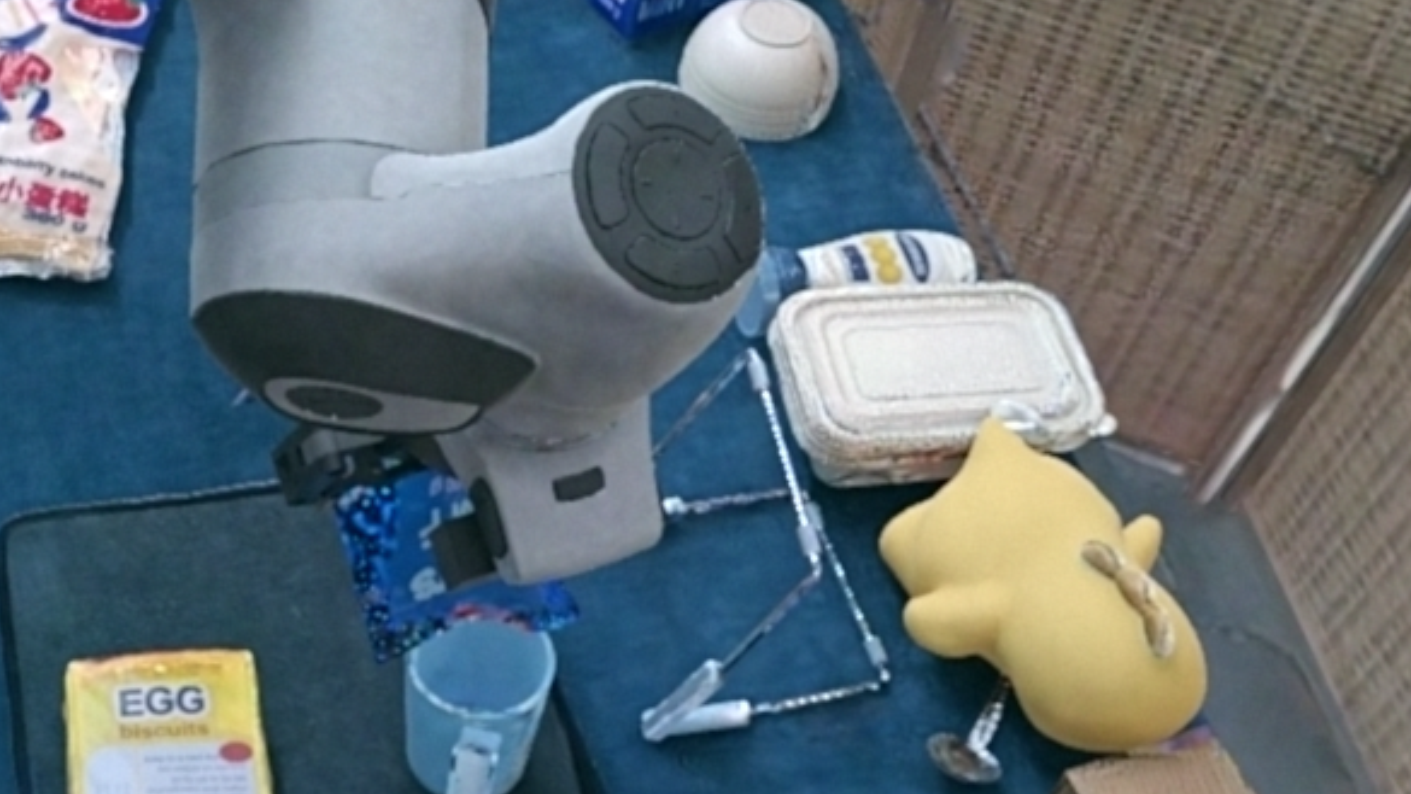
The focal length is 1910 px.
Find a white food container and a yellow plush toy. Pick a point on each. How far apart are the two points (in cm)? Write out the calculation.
White food container: at (1016, 348), depth ≈ 117.3 cm
Yellow plush toy: at (1089, 655), depth ≈ 100.1 cm
Difference across the image ≈ 19.1 cm
Depth difference = 117.3 − 100.1 = 17.2 cm
Total distance = √(difference across the image² + depth difference²) = √(19.1² + 17.2²) = 25.7 cm
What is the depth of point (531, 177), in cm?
57.4
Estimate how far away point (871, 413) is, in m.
1.13
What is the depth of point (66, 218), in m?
1.23
